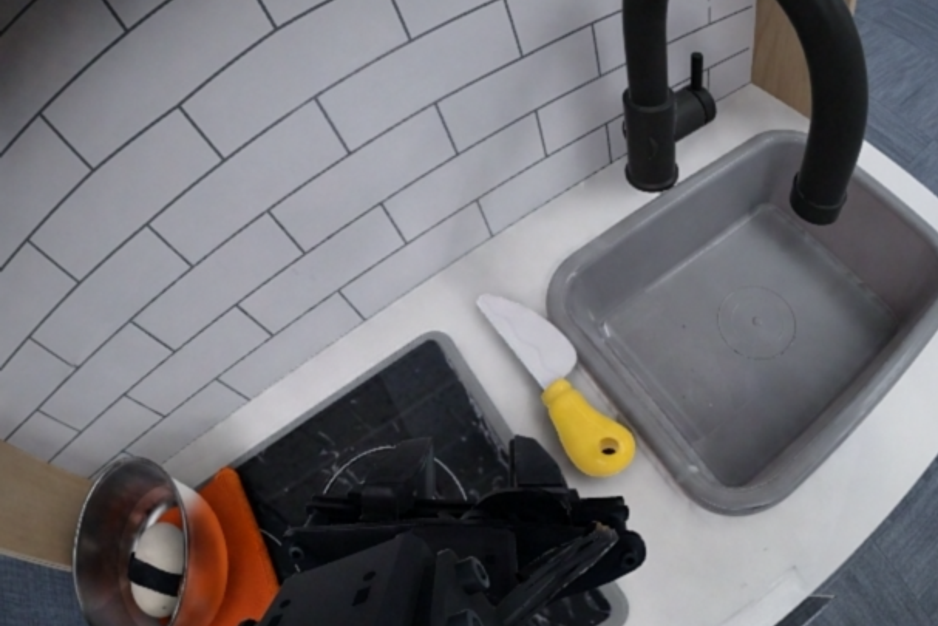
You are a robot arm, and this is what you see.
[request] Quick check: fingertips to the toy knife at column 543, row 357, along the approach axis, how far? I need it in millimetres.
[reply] 83 mm
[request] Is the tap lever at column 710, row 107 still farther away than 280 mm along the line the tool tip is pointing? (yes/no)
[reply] No
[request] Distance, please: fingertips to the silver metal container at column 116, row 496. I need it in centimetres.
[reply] 25.2 cm
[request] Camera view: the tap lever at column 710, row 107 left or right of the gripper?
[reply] Right
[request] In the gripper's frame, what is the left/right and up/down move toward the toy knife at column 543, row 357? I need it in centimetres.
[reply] 3.5 cm right, 2.5 cm up
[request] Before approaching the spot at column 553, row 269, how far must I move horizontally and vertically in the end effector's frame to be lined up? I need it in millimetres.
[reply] 45 mm right, 70 mm up
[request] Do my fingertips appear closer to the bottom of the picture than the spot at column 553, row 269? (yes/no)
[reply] Yes
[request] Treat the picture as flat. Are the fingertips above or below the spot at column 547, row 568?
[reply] Above
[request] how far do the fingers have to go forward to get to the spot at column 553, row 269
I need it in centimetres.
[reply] 12.4 cm
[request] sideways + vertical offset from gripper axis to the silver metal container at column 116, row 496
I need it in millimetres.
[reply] 237 mm left, 68 mm down
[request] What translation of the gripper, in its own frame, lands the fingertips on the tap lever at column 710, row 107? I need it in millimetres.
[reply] 145 mm right, 176 mm up, 115 mm forward
